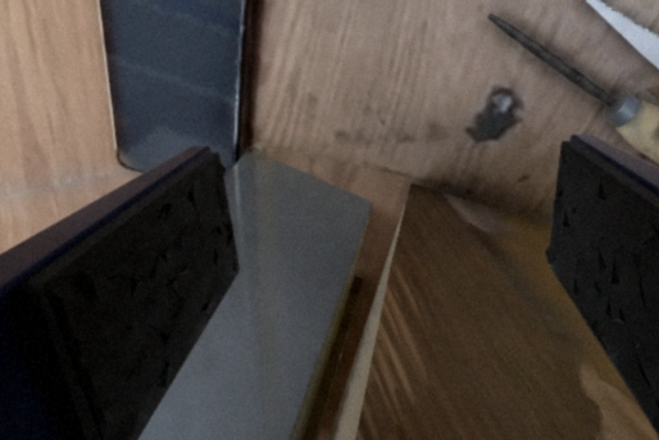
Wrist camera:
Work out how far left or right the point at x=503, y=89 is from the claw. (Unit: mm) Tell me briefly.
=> Close to 58 millimetres to the right.
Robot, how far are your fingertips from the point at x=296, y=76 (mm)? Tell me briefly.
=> My estimate: 196 millimetres.
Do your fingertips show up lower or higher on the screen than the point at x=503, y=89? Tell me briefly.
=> The fingertips are lower in the image.
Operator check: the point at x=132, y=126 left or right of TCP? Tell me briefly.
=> I'd say left.
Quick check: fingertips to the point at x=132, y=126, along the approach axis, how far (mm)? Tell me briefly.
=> Close to 205 millimetres.
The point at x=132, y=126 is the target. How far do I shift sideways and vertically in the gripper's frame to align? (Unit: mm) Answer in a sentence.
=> The gripper should go 158 millimetres to the left and 26 millimetres down.
